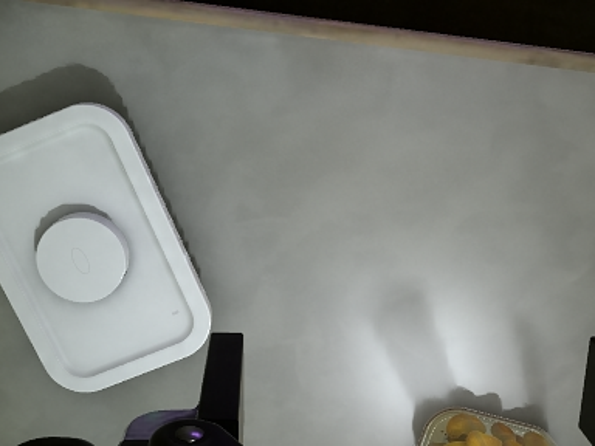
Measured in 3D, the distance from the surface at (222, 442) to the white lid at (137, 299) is 0.34 meters.
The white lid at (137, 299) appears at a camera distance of 0.44 meters.
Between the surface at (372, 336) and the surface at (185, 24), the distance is 0.22 meters.
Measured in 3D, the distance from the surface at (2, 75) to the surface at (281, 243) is 0.19 meters.
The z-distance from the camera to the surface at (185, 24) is 0.43 meters.
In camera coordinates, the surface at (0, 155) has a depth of 0.41 meters.
